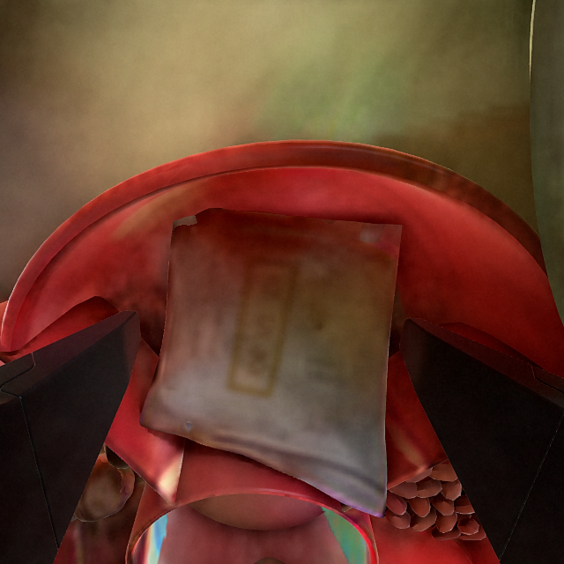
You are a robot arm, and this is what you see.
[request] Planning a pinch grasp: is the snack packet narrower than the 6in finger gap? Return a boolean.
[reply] true
